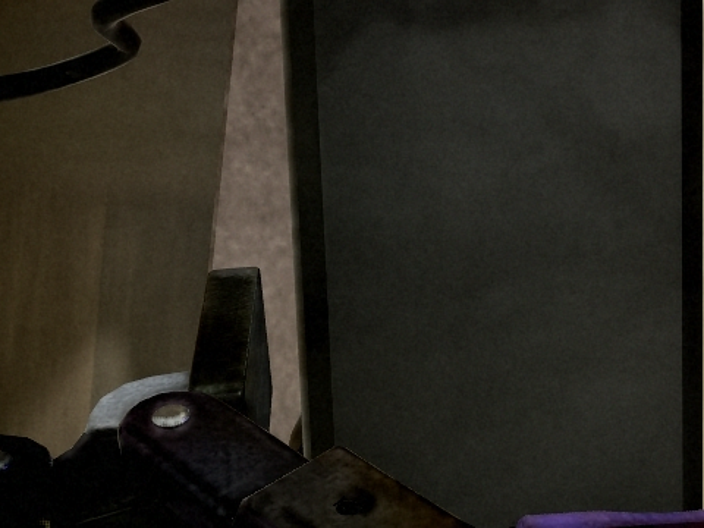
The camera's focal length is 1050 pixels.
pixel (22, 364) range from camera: 0.94m.
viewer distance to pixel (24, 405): 0.95m.
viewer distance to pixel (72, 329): 0.94m.
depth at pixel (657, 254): 0.16m.
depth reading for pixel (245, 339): 0.13m.
